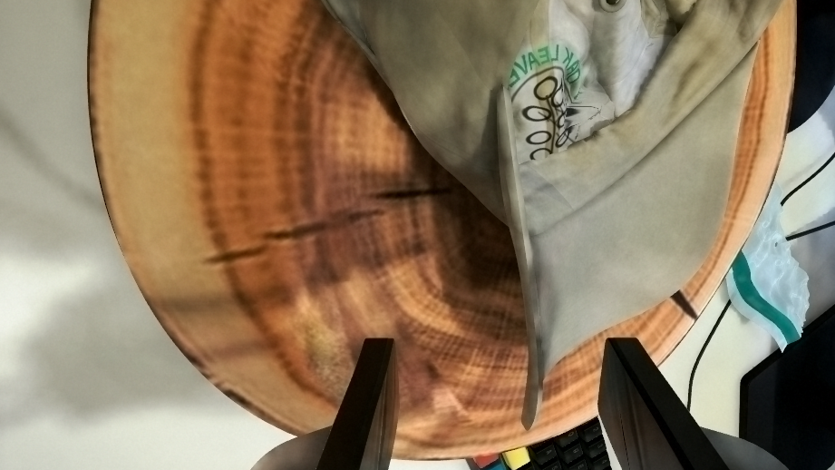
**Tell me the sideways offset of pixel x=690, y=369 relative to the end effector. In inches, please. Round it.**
9 inches right

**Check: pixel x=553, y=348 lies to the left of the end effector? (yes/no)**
no

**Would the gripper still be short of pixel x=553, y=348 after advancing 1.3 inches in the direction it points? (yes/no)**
yes

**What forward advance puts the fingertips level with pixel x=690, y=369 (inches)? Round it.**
10 inches

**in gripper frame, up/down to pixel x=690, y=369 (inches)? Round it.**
8 inches down

